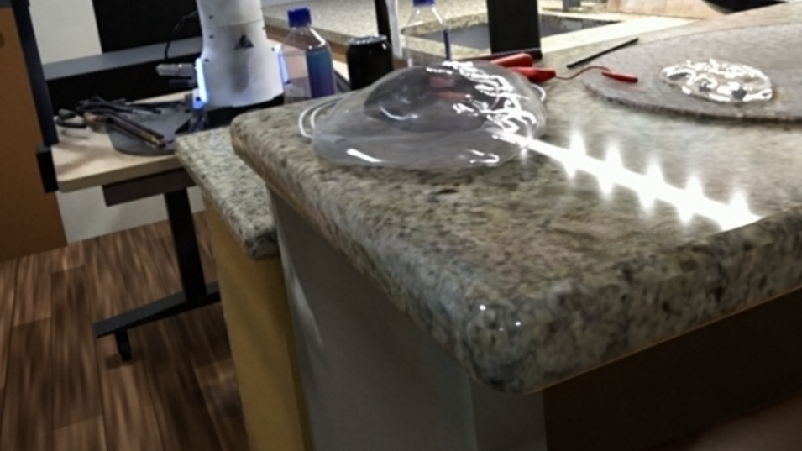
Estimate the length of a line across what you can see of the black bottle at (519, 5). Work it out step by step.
Physical size ≈ 7.1 cm
Opposite edges: (486, 8), (538, 4)
Size in pixels = √((538 − 486)² + (8 − 4)²) = 52 px
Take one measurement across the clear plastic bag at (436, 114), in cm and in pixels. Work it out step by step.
Physical size ≈ 17.0 cm
Opposite edges: (320, 120), (545, 109)
Size in pixels = √((545 − 320)² + (120 − 109)²) = 225 px
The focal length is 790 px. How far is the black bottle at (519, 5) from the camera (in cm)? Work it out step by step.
Depth = focal length × physical size / size in pixels = 790 × 7.1 / 52 = 107.9 cm
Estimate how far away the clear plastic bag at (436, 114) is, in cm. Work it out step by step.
Depth = focal length × physical size / size in pixels = 790 × 17.0 / 225 = 59.7 cm
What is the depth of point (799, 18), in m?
0.896
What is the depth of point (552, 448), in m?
0.815
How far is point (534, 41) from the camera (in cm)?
110.0
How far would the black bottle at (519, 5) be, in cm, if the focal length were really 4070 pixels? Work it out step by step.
Depth = focal length × physical size / size in pixels = 4070 × 7.1 / 52 = 555.7 cm
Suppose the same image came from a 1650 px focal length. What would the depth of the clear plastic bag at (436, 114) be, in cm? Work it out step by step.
Depth = focal length × physical size / size in pixels = 1650 × 17.0 / 225 = 124.7 cm
